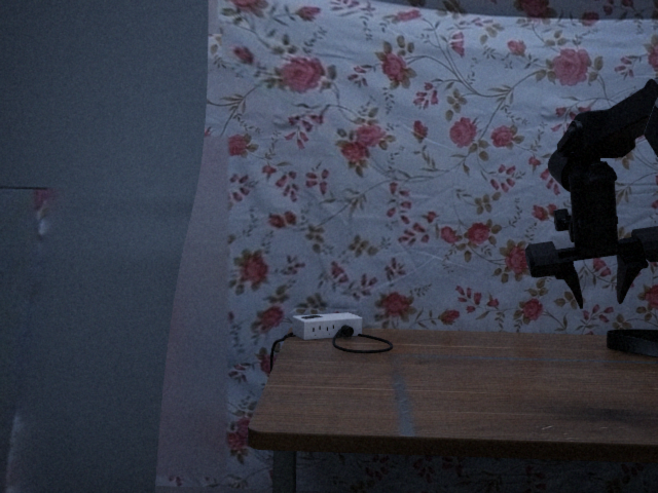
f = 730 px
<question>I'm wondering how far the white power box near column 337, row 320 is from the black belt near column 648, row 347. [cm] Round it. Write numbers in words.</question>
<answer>sixty-three centimetres</answer>
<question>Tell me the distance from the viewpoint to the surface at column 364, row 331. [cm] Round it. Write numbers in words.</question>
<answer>one hundred sixty-four centimetres</answer>
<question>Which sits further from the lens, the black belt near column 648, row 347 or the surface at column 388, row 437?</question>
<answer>the black belt near column 648, row 347</answer>
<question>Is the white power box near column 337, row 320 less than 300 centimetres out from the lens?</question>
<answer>yes</answer>
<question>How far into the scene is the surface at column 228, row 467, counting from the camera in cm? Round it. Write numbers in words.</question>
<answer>one hundred seventy-three centimetres</answer>
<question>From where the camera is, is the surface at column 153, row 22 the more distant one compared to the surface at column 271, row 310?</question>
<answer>yes</answer>
